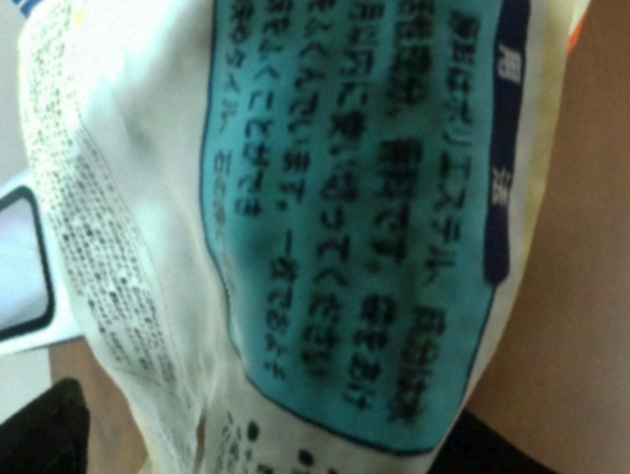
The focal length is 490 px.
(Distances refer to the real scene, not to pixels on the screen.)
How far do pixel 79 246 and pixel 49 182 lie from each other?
0.048ft

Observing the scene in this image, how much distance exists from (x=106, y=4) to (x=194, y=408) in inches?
2.81

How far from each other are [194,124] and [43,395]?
5.8 cm

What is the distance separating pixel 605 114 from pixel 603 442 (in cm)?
9.2

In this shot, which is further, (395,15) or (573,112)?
(573,112)

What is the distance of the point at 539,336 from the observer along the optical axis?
135 mm

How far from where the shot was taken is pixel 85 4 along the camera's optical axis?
6.6 centimetres

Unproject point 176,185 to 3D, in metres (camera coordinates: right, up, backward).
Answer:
(-0.017, 0.007, -0.059)

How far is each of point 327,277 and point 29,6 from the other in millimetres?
112

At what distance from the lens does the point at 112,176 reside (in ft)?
0.236

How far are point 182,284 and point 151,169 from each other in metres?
0.020

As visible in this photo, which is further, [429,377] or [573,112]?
[573,112]

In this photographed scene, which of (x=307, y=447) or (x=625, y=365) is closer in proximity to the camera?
(x=307, y=447)

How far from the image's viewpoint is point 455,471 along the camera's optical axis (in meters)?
0.068

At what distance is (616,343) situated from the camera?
0.393 ft

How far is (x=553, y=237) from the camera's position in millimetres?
131

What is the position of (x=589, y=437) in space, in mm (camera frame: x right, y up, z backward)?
(85, -56, -124)

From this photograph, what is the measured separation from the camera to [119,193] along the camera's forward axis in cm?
7.3

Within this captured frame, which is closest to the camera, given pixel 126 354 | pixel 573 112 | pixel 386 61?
pixel 386 61

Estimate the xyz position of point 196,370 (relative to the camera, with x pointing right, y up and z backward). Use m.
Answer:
(-0.020, -0.023, -0.078)

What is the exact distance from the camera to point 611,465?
0.389ft

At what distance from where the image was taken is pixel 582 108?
12.2 centimetres

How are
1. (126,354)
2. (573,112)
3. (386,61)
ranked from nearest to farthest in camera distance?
(386,61), (126,354), (573,112)
